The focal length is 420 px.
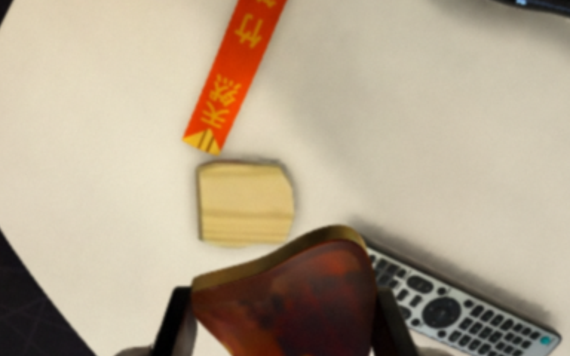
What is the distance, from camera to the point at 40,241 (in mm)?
308

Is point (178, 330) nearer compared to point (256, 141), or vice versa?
point (178, 330)

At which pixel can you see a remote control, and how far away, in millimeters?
[444, 319], 321 millimeters

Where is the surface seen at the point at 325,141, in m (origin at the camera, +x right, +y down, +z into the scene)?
(0.028, -0.025, 0.287)

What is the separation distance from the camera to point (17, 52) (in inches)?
10.12

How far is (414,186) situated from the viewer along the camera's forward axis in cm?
30.2

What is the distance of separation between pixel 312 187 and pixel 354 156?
1.44 inches

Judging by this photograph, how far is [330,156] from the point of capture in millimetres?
291

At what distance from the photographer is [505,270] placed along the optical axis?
1.091ft

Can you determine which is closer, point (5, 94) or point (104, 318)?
point (5, 94)

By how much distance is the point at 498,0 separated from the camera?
0.237 metres

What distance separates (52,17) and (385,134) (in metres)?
0.223

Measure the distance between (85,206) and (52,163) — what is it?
0.037 m

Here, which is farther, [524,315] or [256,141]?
[524,315]

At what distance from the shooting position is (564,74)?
10.84 inches

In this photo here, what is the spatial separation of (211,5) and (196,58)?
3.3cm

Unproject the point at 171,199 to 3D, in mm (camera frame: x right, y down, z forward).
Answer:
(-82, 15, 299)

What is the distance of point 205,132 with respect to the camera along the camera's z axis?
0.276 metres

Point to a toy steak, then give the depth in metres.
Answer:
[303,331], 0.149 metres

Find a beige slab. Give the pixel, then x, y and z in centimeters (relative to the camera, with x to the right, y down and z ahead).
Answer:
(223,211), at (-4.4, 2.4, 29.6)
